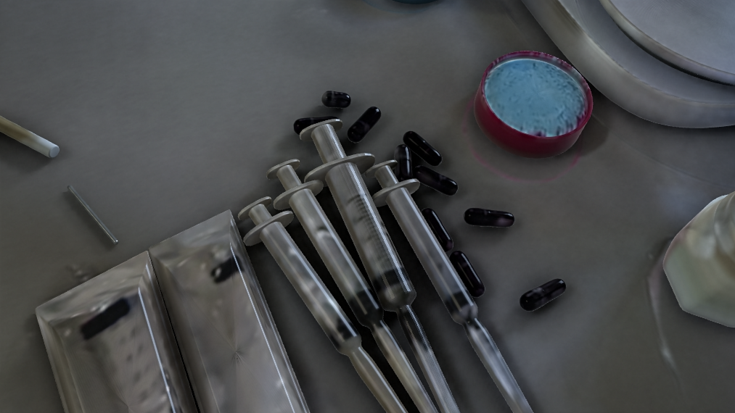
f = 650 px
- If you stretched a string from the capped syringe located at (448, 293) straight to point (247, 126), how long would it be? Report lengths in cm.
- ~11.5 cm
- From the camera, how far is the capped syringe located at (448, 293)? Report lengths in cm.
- ~24.2 cm
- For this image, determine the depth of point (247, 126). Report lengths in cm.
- ~28.5 cm
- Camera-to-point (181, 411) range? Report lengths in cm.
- ~21.5 cm
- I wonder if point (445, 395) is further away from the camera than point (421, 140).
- No
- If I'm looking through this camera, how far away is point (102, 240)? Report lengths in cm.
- ~25.2 cm
